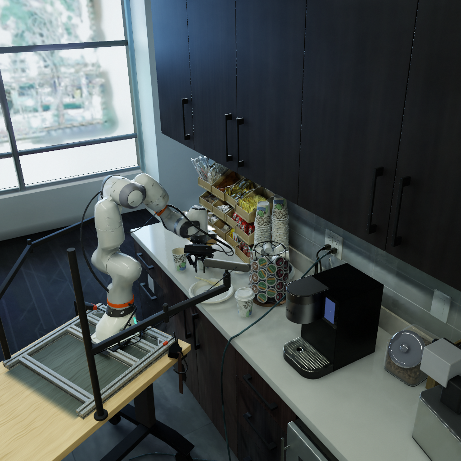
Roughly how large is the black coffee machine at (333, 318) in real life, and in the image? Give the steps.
Real size ≈ 41.7 cm
Endpoints: (331, 372), (335, 266)
Size in the image = √((335 - 331)² + (372 - 266)²) = 106 px
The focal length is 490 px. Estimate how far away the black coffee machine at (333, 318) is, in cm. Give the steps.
Distance = focal length · real size / size in the image = 490 · 41.7 / 106 = 192.8 cm
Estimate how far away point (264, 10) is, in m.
1.792
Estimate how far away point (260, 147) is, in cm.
202.7
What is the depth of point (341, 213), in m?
1.679
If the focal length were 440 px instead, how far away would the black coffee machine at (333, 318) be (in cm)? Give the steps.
Distance = focal length · real size / size in the image = 440 · 41.7 / 106 = 173.1 cm
